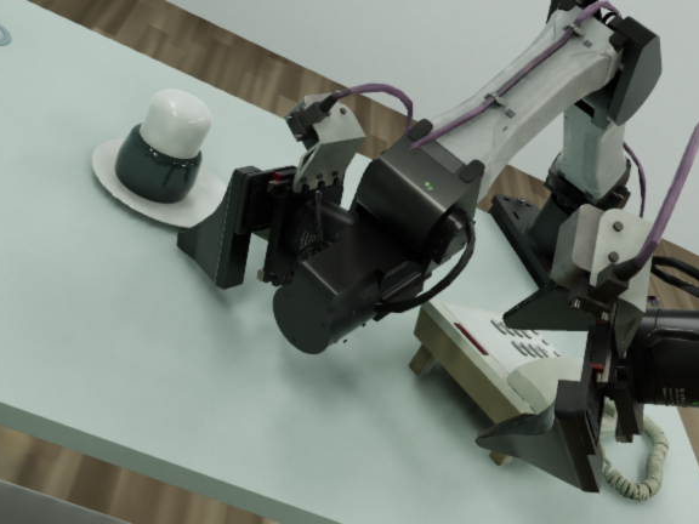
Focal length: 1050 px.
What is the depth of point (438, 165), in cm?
76.9
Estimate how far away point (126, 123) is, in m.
1.036
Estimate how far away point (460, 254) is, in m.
1.168
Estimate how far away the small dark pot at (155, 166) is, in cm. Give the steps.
Real size ≈ 7.1 cm
Opposite edges: (119, 149), (193, 184)
Size in the image = sqrt((193 - 119)^2 + (184 - 149)^2) = 82 px
Depth = focal length * real size / size in the image = 1050 * 7.1 / 82 = 90.9 cm
